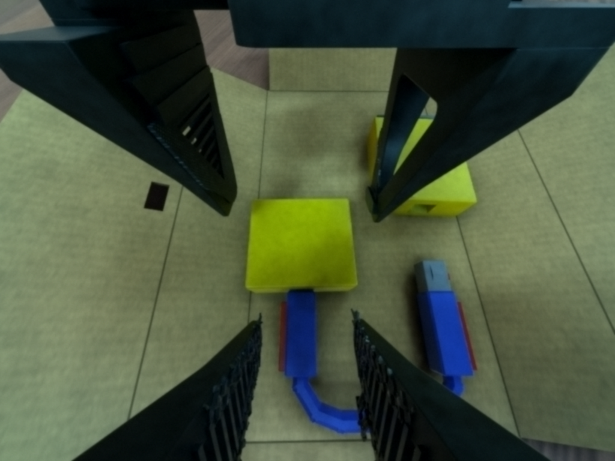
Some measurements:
how much do we translate the arm in the plane at right angles to the fingers to target the surface at 545,193

right 6.3 inches / up 1.9 inches

My fingers vs the yellow block located at 311,236: how far apart, left to right?

right 0.1 inches

Check the distance from my fingertips to the cable connector located at 435,312.

around 3.0 inches

How much left-right adjustment before the fingers are lined up with the surface at 587,131?

right 7.5 inches

How far should I advance the hand so its fingertips are level with the yellow block located at 311,236?

around 1.9 inches

